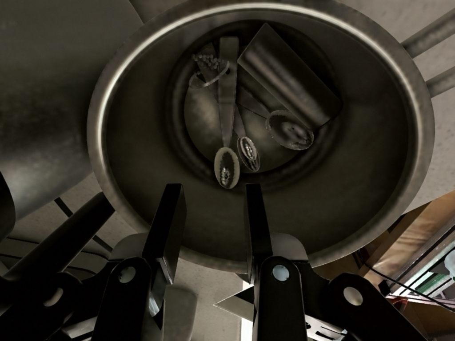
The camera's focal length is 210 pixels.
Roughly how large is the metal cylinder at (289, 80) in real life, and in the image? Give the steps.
Real span ≈ 8.3 cm
Edges: (251, 41), (331, 122)
Apparent span = √((331 − 251)² + (122 − 41)²) = 114 px
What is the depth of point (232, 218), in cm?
20.1
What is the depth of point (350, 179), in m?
0.15
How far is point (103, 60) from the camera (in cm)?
11.2
